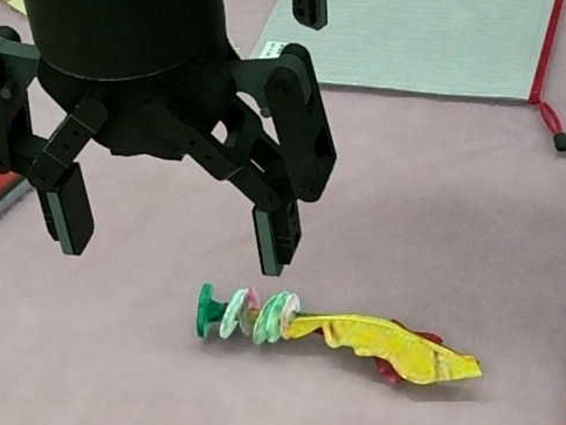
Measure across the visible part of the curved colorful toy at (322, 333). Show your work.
True size ≈ 19.5 cm
Edge pixels: (198, 304), (480, 370)
Size in pixels = √((480 - 198)² + (370 - 304)²) = 290 px
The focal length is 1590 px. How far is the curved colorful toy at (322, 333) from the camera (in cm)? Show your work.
Distance from the camera = focal length · true size / size in pixels = 1590 · 19.5 / 290 = 106.9 cm
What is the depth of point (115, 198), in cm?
122.1
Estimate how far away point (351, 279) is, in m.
1.128
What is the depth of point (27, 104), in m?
0.673
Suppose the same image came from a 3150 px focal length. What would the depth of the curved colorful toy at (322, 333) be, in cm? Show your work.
Distance from the camera = focal length · true size / size in pixels = 3150 · 19.5 / 290 = 211.8 cm
